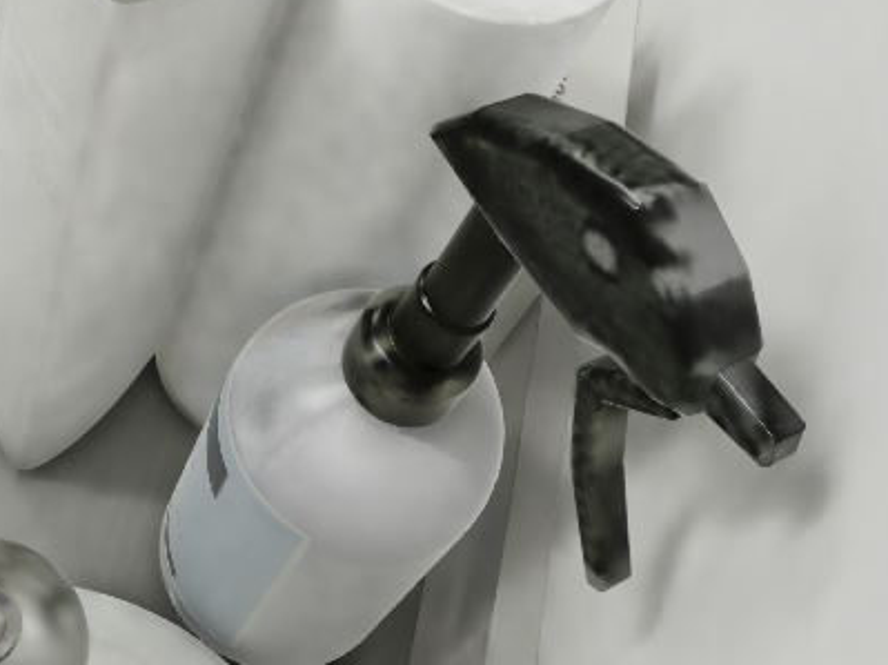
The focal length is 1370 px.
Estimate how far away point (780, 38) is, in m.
0.443
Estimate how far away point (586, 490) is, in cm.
34.9
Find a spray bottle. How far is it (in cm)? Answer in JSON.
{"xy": [277, 532], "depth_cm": 42.7}
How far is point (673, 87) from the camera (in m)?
0.537
